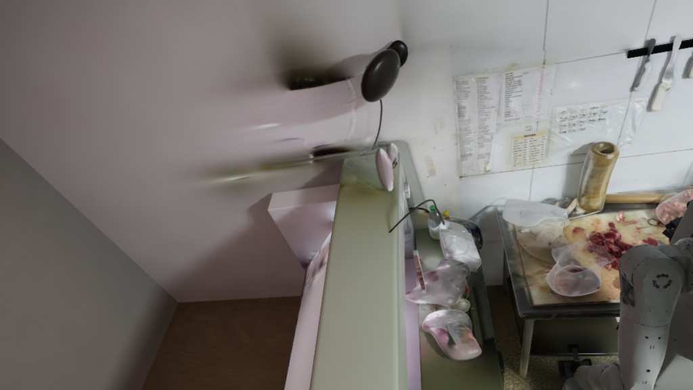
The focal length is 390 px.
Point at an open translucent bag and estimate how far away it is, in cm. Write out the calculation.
Position in the image: (577, 266)
Endpoints: (574, 295), (585, 241)
Apparent size = sqrt((585 - 574)^2 + (295 - 241)^2) = 55 px
Physical size ≈ 24.2 cm
Distance from the camera = focal length * physical size / apparent size = 390 * 24.2 / 55 = 171.6 cm
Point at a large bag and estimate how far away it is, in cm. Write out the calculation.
Position in the image: (449, 278)
Endpoints: (436, 303), (441, 260)
Apparent size = sqrt((441 - 436)^2 + (303 - 260)^2) = 43 px
Physical size ≈ 22.1 cm
Distance from the camera = focal length * physical size / apparent size = 390 * 22.1 / 43 = 200.4 cm
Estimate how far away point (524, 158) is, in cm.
198.4
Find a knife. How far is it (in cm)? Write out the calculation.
Position in the image: (637, 88)
Endpoints: (637, 90), (655, 39)
Apparent size = sqrt((655 - 637)^2 + (90 - 39)^2) = 54 px
Physical size ≈ 21.3 cm
Distance from the camera = focal length * physical size / apparent size = 390 * 21.3 / 54 = 153.8 cm
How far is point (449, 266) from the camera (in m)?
1.970
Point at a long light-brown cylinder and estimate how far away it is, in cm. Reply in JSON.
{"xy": [618, 200], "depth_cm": 200.1}
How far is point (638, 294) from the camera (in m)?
1.053
